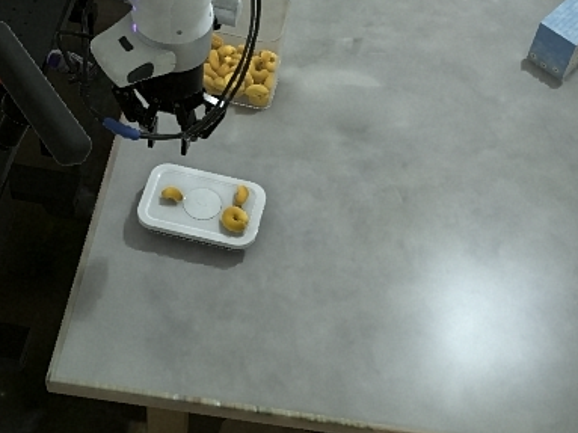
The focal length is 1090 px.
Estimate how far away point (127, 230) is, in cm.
144.9
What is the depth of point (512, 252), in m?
1.492
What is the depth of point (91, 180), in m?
2.415
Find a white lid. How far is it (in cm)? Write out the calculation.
Pixel: (183, 224)
Opposite edges: (143, 193), (260, 220)
Size in pixels = sqrt((260 - 143)^2 + (220 - 193)^2) = 120 px
Real size: about 16.1 cm
Distance from the camera = focal length * real size / size in pixels = 1090 * 16.1 / 120 = 146.2 cm
